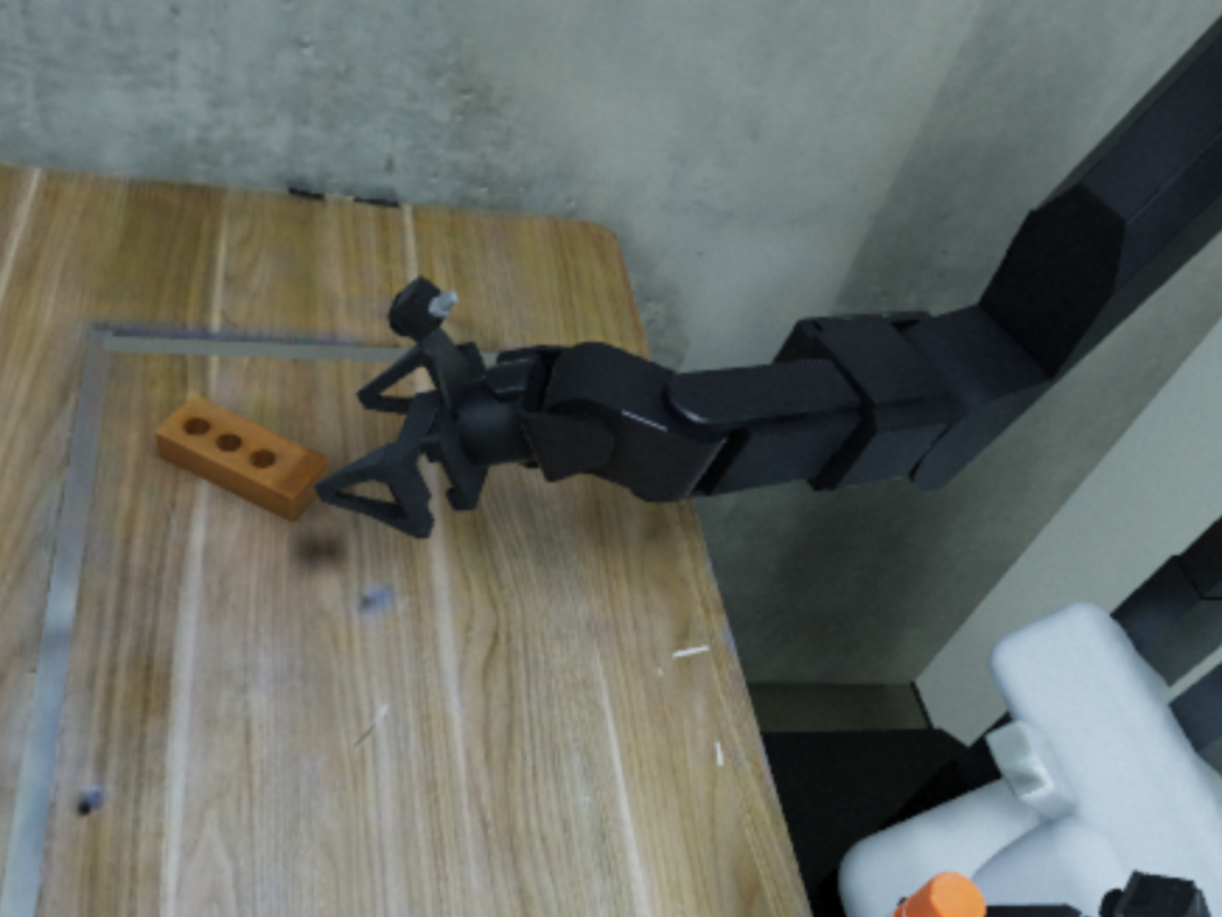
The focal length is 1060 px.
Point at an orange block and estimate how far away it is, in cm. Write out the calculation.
Location: (203, 433)
Endpoints: (224, 487), (255, 424)
Size in pixels = √((255 - 224)² + (487 - 424)²) = 70 px
True size ≈ 5.4 cm
Distance = focal length · true size / size in pixels = 1060 · 5.4 / 70 = 81.8 cm
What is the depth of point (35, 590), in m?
0.711
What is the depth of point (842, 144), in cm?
107.7
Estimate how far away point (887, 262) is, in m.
1.199
